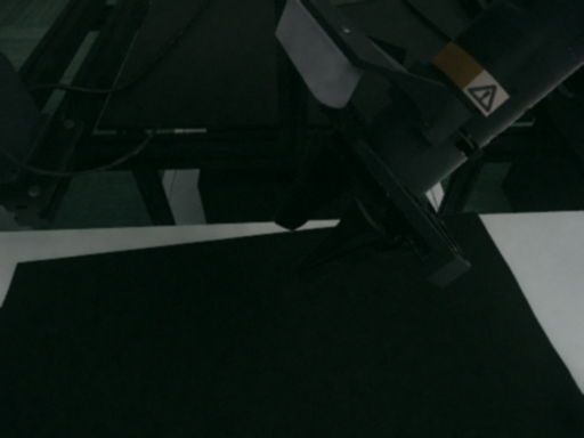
- How far from the camera would you say the spot at column 177, row 186 is (cm)? Roughly is fine.
- 100 cm.
- How far is the spot at column 46, row 49 to the spot at column 177, row 186 (cm)? Roughly is fine.
- 47 cm.
- So how far away from us is the spot at column 362, row 292 in this picture (cm)? Roughly is fine.
- 36 cm.
- Between the spot at column 104, row 254 and the spot at column 46, row 49, how much farther out is the latter (cm)? Roughly is fine.
- 18 cm.
- What's the as-the-crow-flies distance from the spot at column 527, row 363 to the spot at column 381, row 437 (cm)? Roughly is fine.
- 13 cm.
- Estimate the true distance between the spot at column 362, row 292 and the spot at column 0, row 207. In cm, please. Roughly is fine.
- 107 cm.
- which of the spot at column 0, row 207 and the spot at column 381, row 437 does the camera see from farther away
- The spot at column 0, row 207.
- So how far away from us is the spot at column 527, row 363 in this picture (cm)? Roughly is fine.
- 32 cm.
